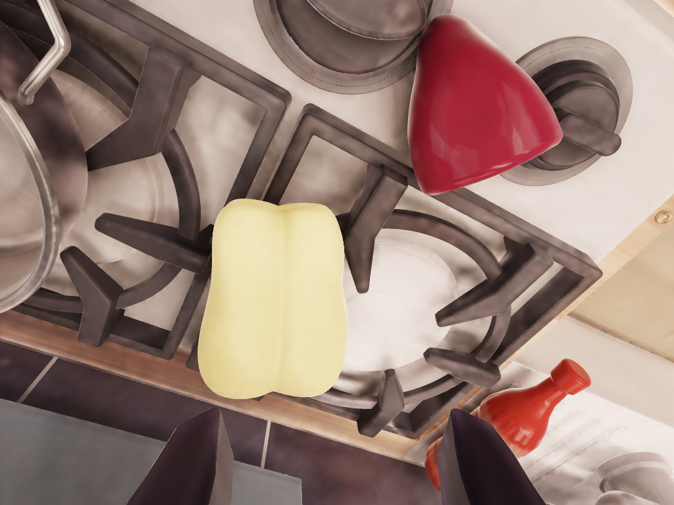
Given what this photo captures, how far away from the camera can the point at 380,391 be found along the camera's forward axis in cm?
18.9

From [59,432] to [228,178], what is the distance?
12.7 cm

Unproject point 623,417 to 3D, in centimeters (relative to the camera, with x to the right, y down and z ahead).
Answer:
(18.4, 10.6, 24.7)

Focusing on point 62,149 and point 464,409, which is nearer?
point 62,149

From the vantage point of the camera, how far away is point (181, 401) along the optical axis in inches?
8.93

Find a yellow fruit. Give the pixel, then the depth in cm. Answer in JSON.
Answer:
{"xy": [291, 263], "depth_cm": 10.1}

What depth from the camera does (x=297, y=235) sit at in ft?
0.33

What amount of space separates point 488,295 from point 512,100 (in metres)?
0.08

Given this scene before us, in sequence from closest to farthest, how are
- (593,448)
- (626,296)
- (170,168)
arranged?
1. (170,168)
2. (593,448)
3. (626,296)

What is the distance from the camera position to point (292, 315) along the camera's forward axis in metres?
0.10

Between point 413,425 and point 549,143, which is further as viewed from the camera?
point 413,425

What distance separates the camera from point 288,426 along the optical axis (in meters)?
0.25

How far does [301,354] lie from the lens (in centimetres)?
10.4

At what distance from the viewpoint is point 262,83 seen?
11.9cm

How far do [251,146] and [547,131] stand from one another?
3.37 inches

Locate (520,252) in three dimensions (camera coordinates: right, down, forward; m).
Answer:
(0.070, 0.000, 0.147)

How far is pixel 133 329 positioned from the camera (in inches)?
7.01

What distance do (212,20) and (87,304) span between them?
114 mm
